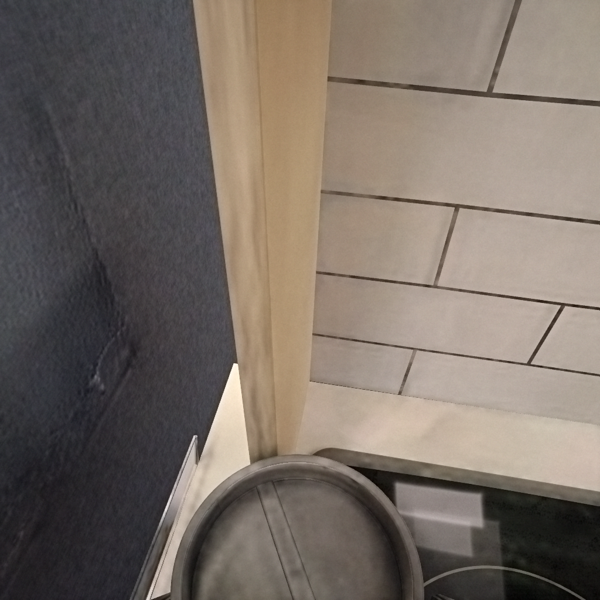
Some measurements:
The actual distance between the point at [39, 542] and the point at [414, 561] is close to 0.32 metres.
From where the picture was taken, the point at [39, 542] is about 0.33 metres away.
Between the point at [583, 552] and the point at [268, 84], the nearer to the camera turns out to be the point at [268, 84].
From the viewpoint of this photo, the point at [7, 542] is 0.30 metres away.
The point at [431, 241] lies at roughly 0.17 metres from the camera.
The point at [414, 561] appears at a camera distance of 0.12 metres.
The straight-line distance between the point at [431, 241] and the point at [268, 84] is 0.11 metres.
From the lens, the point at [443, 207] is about 0.16 metres away.
